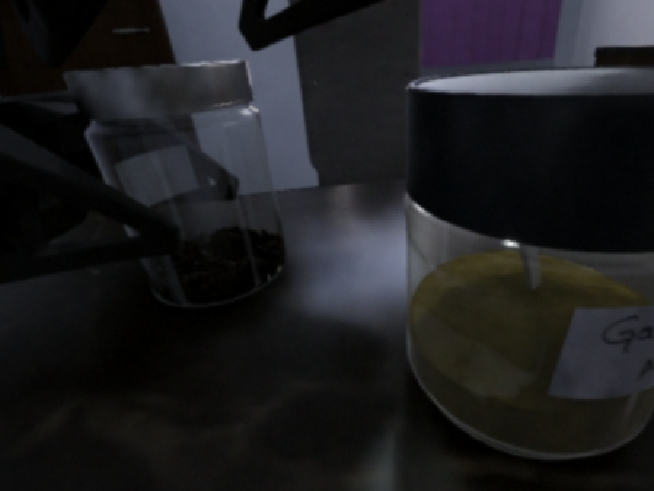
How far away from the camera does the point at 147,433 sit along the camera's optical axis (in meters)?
0.138

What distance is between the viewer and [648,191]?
0.058 meters

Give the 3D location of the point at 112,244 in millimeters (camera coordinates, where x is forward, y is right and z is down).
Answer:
(178, -95, -1)

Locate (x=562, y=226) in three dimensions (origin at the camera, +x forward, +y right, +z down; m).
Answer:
(0.066, 0.047, -0.004)

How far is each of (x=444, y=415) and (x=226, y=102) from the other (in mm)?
157

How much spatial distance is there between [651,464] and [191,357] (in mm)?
174

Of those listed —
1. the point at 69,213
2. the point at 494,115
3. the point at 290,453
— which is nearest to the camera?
the point at 494,115

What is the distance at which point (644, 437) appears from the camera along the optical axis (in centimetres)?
10.5

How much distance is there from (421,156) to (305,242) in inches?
6.89

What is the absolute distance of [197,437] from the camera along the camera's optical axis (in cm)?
13.3

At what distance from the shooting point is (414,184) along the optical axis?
96 millimetres

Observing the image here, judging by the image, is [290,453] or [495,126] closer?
[495,126]

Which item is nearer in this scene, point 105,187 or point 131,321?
point 105,187

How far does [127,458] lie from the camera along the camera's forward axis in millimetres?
130

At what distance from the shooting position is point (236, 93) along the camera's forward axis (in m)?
0.173

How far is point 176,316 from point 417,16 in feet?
1.679

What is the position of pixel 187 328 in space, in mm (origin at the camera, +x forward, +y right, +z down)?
(189, -67, 41)

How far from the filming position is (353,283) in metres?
0.206

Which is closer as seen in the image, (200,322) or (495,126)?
(495,126)

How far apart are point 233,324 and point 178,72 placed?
0.114 meters

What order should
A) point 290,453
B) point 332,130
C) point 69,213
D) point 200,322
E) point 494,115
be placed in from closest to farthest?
point 494,115 → point 290,453 → point 200,322 → point 69,213 → point 332,130

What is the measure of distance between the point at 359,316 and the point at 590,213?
0.127 metres

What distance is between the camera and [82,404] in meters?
0.155
